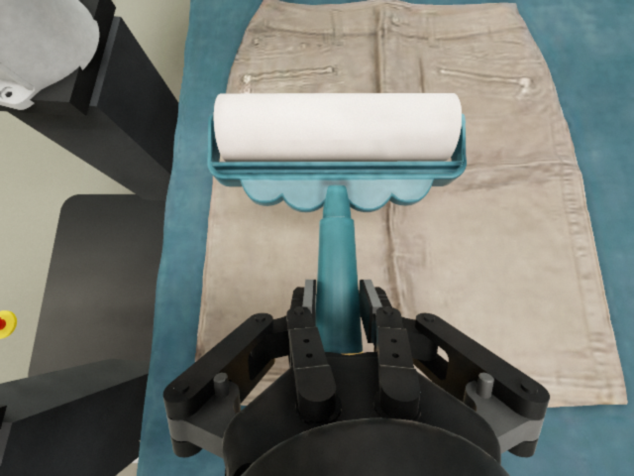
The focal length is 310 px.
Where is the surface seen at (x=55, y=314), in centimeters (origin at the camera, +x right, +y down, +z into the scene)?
(-73.7, 21.7, 87.8)

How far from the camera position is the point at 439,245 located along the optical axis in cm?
34.2

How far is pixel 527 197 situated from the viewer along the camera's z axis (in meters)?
0.350

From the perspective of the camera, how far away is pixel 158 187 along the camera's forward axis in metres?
0.661

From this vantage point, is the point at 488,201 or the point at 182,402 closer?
the point at 182,402

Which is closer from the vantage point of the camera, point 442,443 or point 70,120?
point 442,443

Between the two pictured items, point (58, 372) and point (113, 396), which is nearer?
point (113, 396)

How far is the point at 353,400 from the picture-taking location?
4.08 inches

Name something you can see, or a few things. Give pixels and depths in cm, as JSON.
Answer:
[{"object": "lint roller", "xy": [387, 133], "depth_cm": 19.9}]

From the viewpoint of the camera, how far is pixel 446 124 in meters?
0.197

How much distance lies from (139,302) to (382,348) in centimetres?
94.1

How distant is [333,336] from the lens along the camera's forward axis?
184 mm

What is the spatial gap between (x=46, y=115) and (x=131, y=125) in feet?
0.327

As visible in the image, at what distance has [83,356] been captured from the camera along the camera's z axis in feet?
2.794

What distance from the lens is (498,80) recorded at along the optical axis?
389 millimetres

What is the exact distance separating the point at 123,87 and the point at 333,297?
45.2cm

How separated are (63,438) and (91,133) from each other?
0.406 metres

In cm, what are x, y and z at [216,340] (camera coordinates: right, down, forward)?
(-10.3, 10.5, 31.9)
